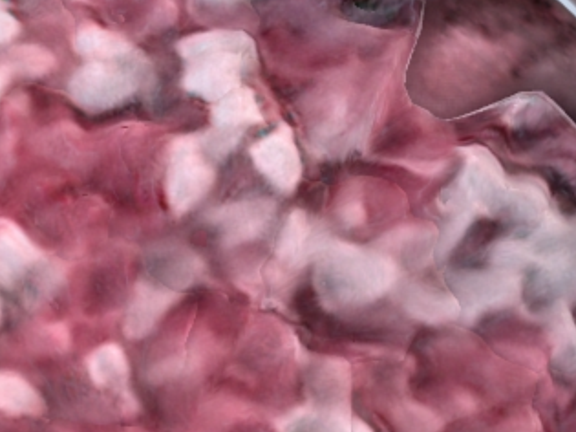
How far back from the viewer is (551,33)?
0.20 m

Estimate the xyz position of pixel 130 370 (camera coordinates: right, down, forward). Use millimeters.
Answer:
(-29, 29, 193)

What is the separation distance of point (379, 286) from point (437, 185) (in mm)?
22

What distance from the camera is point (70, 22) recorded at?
20.3 cm

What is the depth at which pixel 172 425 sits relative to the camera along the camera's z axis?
0.19m

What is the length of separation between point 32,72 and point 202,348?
6.2cm

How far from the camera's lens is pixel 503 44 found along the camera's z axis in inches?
8.10

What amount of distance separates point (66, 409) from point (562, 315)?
94 mm

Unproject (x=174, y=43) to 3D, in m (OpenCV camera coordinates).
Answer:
(-0.023, -0.035, 0.208)

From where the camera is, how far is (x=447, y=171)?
196 mm

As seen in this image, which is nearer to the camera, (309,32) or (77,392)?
(77,392)

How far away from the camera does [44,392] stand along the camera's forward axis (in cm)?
19.1

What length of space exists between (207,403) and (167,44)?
7.2 cm

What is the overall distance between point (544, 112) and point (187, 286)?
0.08m

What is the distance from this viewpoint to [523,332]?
19.7cm

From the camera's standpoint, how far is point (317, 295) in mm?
202

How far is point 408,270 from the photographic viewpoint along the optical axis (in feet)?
0.66

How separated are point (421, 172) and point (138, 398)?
6.8 cm

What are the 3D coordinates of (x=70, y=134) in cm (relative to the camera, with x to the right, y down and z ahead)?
(-4.1, -1.5, 19.5)
